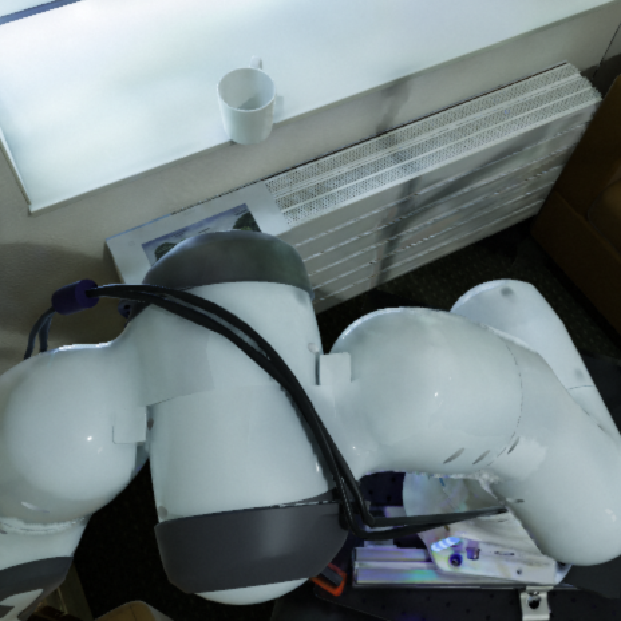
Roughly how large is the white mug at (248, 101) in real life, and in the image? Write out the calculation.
Physical size ≈ 12.2 cm
Edges: (242, 67), (257, 142)
Apparent size = √((257 − 242)² + (142 − 67)²) = 76 px
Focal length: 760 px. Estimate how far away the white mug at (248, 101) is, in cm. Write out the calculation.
Depth = focal length × physical size / apparent size = 760 × 12.2 / 76 = 122.0 cm
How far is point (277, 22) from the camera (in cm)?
140.7
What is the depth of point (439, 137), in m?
1.51
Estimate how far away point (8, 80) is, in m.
1.28
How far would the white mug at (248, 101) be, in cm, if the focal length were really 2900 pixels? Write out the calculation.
Depth = focal length × physical size / apparent size = 2900 × 12.2 / 76 = 465.5 cm
